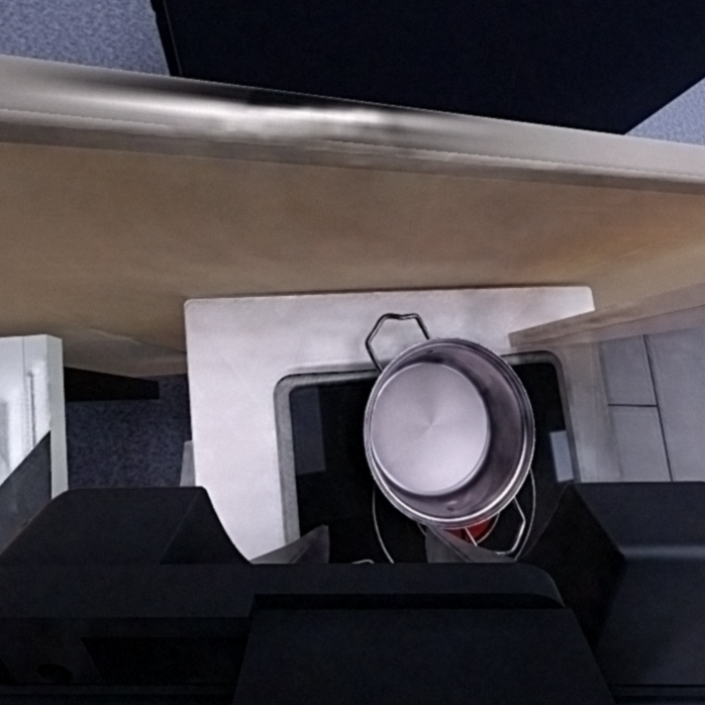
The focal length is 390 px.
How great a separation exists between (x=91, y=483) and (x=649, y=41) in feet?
3.601

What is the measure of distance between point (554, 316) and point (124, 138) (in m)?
0.263

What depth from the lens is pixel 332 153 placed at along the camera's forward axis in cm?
9.3

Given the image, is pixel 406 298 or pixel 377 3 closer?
pixel 406 298

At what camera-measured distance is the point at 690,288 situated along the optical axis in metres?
0.148

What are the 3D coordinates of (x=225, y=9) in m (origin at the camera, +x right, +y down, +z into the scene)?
(-0.126, -0.343, 0.385)

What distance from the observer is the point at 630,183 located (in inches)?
4.80

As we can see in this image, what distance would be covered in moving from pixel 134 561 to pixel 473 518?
0.638 ft

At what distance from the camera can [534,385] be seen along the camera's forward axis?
0.830 feet

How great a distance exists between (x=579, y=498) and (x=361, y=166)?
87 millimetres

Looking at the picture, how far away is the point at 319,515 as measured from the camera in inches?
8.38

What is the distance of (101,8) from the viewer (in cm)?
84.3

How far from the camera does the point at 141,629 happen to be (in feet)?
0.120

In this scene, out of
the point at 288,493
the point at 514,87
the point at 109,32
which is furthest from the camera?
the point at 109,32

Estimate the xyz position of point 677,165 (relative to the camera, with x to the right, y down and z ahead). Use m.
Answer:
(0.103, -0.059, 0.121)

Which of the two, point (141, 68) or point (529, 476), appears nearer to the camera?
point (529, 476)

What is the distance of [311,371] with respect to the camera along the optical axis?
22.4cm
